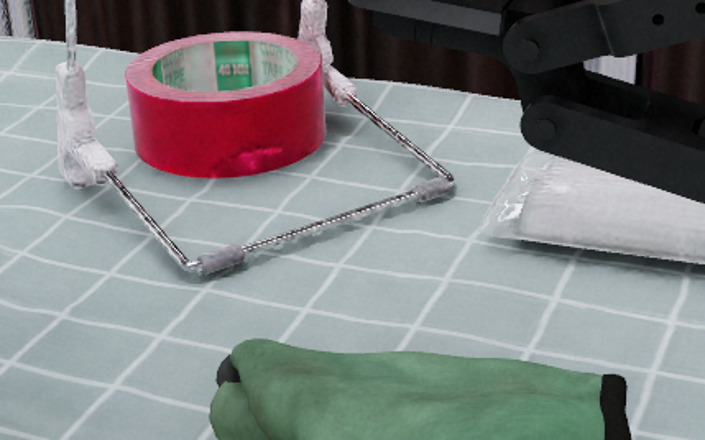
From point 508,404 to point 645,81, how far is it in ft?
1.657

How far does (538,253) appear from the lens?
60.6 cm

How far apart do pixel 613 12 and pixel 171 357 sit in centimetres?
30.4

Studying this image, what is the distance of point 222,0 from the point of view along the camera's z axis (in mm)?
1048

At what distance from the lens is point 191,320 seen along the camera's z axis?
0.568m

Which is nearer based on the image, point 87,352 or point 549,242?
point 87,352

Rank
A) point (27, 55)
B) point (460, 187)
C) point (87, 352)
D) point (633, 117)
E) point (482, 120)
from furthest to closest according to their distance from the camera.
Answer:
1. point (27, 55)
2. point (482, 120)
3. point (460, 187)
4. point (87, 352)
5. point (633, 117)

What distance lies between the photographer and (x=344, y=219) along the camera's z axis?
0.630 meters

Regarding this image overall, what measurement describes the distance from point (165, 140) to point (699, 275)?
0.269 m

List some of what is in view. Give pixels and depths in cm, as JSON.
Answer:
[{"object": "silver metal frame stand", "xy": [99, 166], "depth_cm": 64.5}, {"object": "red tape roll", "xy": [193, 115], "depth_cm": 67.1}]

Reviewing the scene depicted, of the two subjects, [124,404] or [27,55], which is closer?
[124,404]

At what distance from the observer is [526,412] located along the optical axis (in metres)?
0.418

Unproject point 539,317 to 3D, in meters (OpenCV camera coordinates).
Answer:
(0.076, 0.040, 0.559)

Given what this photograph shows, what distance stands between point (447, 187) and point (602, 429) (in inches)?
10.04

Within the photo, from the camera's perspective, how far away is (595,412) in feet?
1.387

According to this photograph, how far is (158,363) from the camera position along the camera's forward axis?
1.771 ft

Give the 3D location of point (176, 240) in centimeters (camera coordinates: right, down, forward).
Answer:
(-8.2, 1.0, 63.1)

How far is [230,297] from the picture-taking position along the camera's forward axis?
0.584 meters
